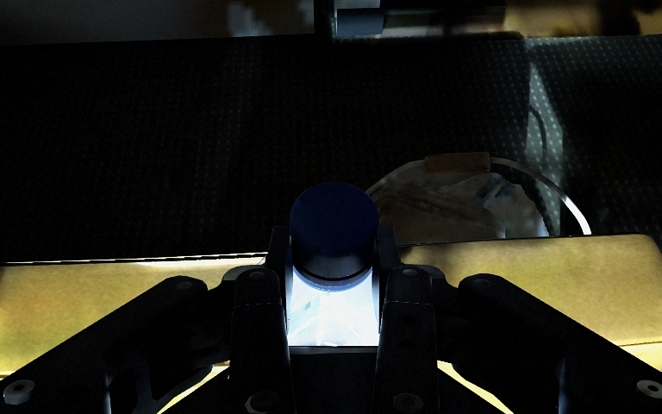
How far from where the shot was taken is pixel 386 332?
11.3cm

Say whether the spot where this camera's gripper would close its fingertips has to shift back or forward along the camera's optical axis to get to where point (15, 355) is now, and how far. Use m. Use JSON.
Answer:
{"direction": "forward", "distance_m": 0.216}

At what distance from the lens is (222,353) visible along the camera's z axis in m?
0.144

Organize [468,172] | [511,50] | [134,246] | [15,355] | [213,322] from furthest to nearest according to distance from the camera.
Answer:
1. [511,50]
2. [134,246]
3. [468,172]
4. [15,355]
5. [213,322]

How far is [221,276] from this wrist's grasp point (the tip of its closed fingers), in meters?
0.273

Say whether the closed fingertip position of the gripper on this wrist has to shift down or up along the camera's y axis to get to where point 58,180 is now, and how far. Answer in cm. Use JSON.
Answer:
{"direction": "up", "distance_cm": 8.3}

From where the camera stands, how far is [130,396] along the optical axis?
0.127 metres

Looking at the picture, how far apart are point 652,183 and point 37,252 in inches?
59.33

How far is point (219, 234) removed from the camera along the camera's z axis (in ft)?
4.229

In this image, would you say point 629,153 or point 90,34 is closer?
point 629,153

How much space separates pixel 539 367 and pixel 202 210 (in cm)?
125.6

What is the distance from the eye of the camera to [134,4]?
157.4cm

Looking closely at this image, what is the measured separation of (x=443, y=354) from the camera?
14.4 cm

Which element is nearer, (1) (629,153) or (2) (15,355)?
(2) (15,355)

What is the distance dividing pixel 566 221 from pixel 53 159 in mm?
1316

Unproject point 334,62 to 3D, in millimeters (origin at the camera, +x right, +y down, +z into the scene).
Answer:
(9, -432, 1615)

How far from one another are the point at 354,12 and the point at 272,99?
0.370 m

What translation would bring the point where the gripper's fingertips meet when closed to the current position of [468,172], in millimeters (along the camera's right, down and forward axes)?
(265, -82, 848)

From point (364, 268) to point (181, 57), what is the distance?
5.233 ft

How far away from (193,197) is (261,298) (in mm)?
1259

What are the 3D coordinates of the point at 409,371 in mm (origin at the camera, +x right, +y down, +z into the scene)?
(15, 31, 101)

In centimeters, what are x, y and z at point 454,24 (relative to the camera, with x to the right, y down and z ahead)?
(39.0, -57.4, 170.0)

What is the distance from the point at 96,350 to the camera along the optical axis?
11.4cm

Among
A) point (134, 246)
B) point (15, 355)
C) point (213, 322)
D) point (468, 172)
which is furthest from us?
point (134, 246)

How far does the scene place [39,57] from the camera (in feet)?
5.400

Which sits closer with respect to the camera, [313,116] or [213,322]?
[213,322]

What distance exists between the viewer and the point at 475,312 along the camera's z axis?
0.138 meters
